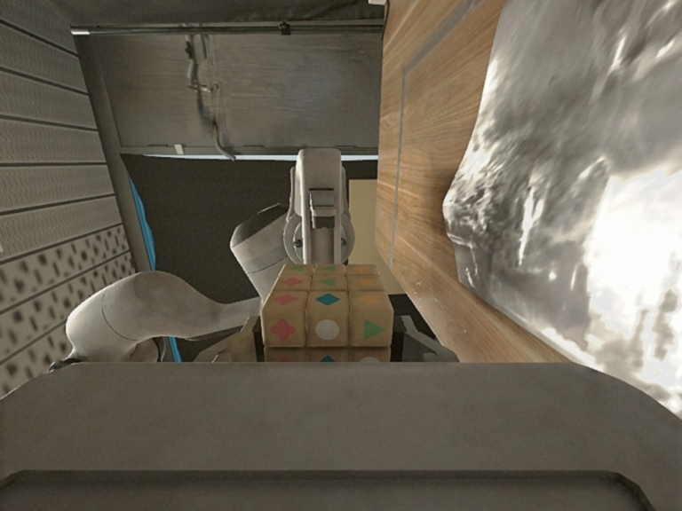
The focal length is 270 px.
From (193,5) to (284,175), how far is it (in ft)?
3.834

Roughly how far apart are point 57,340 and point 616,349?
2.102m

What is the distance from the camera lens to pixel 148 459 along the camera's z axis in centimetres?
6.6

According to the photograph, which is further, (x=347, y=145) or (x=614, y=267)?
(x=347, y=145)

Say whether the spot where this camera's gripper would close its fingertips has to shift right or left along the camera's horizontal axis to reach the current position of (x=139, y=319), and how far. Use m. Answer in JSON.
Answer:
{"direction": "left", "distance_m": 0.301}

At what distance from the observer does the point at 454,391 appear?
0.279 feet

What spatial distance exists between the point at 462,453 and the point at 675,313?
178mm

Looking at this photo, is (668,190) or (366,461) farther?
(668,190)

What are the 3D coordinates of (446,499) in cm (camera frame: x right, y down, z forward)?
(2.3, 5.4, 6.1)

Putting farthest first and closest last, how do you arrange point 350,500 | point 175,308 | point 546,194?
point 175,308
point 546,194
point 350,500

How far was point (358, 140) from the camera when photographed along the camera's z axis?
1.949 meters

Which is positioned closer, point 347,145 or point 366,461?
point 366,461

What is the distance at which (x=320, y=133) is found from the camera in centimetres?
191.1

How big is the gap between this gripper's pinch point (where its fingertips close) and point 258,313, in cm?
32.1

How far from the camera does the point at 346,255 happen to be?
34.9 centimetres

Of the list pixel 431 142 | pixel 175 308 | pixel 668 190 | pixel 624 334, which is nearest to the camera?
pixel 668 190

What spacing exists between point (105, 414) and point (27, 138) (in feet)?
6.483

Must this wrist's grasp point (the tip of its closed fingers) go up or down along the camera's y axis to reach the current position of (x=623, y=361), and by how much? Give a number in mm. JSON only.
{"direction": "down", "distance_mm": 30}

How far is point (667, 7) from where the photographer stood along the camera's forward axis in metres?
0.152

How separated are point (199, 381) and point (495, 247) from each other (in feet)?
1.010

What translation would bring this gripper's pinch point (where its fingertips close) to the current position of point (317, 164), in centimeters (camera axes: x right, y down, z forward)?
(-1.5, -11.9, 8.9)

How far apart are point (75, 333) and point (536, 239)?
63.5 cm

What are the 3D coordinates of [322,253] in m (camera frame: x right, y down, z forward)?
(-0.018, -0.002, 0.274)

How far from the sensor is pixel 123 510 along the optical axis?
0.059 metres

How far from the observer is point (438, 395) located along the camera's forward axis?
0.275ft

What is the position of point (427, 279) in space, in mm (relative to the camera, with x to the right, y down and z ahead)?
(157, 44, 496)

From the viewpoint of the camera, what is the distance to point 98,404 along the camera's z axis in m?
0.081
